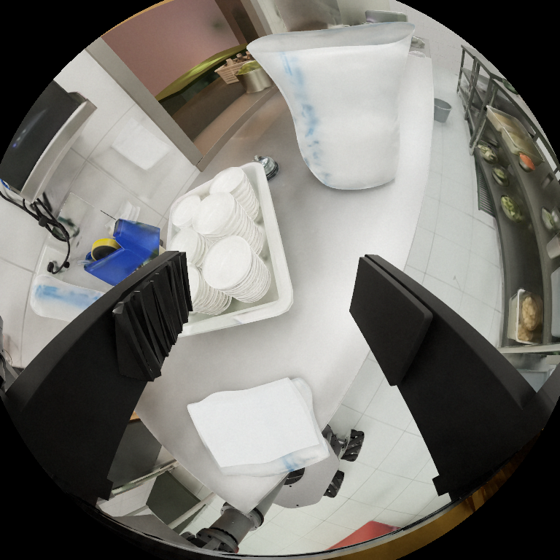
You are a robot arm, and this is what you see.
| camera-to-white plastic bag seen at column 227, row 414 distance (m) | 0.332 |
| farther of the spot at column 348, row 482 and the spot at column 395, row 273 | spot at column 348, row 482 |
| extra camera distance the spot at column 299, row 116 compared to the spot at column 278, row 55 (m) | 0.094 |
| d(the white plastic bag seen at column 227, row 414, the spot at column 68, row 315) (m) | 0.427 |
